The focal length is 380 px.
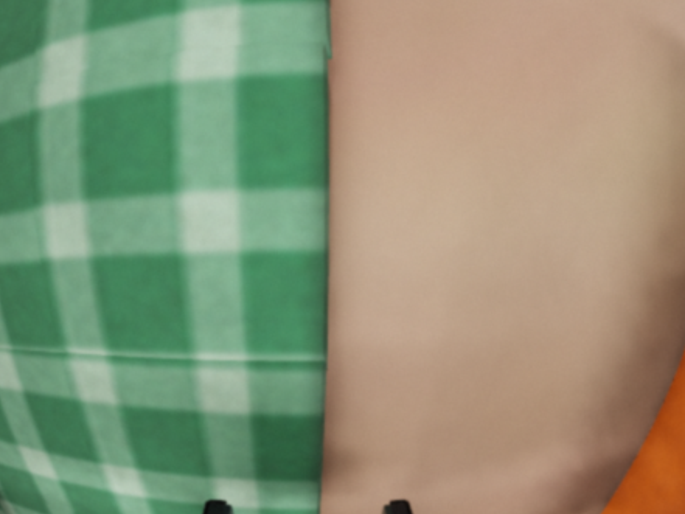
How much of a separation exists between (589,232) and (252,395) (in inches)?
4.21

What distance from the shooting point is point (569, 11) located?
3.30 inches

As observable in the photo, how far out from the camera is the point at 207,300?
8.7cm

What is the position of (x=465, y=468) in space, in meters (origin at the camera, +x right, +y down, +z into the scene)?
(0.044, 0.071, 0.113)

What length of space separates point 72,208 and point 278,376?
6.8cm

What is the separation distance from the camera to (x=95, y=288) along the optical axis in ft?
0.273

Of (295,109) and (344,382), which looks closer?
(295,109)

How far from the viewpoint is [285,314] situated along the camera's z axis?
0.090 metres

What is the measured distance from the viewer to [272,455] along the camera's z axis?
99 mm

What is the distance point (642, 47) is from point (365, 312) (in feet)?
0.417

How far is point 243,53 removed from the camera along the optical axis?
0.076 metres

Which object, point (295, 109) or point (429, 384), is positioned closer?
point (295, 109)

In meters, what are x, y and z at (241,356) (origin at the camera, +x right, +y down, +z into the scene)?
(-0.025, 0.025, 0.091)

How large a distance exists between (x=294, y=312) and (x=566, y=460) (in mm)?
124

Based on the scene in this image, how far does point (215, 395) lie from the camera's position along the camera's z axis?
9.3 cm

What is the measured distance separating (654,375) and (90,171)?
8.01 inches

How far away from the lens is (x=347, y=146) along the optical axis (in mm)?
87

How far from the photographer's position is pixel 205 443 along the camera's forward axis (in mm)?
96

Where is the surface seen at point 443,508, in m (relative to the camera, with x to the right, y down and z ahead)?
(0.040, 0.091, 0.118)
